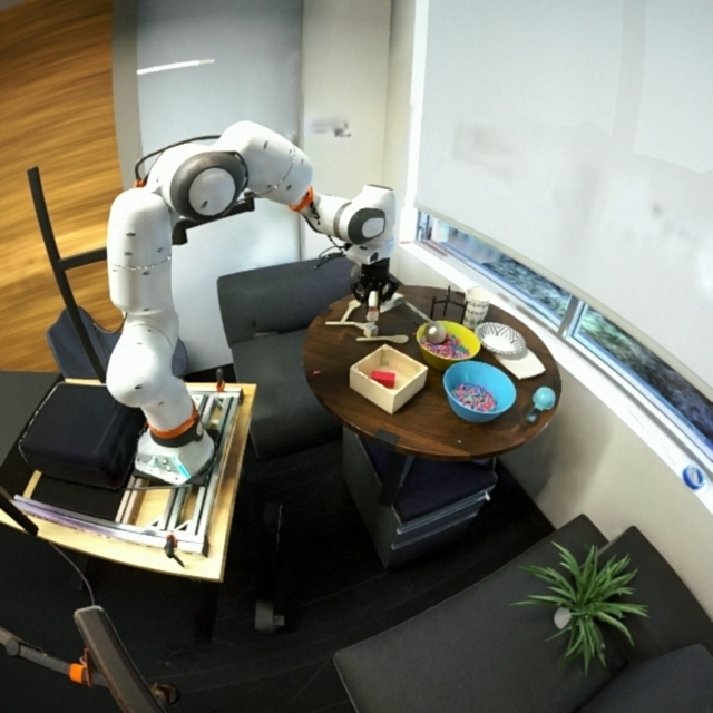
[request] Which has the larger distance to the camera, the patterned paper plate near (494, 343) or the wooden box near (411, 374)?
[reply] the patterned paper plate
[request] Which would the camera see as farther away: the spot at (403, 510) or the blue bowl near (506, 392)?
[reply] the spot at (403, 510)
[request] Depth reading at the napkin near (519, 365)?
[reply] 0.936 m
